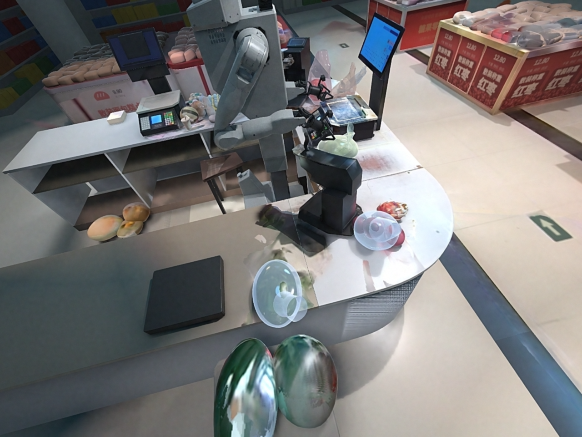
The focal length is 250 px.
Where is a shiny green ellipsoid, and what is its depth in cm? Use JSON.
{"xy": [261, 383], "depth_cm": 78.1}
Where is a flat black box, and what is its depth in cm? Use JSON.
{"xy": [175, 302], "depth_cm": 105.7}
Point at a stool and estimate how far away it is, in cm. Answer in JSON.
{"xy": [228, 163], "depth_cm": 221.9}
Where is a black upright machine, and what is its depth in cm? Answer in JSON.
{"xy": [333, 207], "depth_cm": 112.2}
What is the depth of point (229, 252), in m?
1.244
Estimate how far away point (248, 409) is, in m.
0.728
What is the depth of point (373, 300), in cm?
118.8
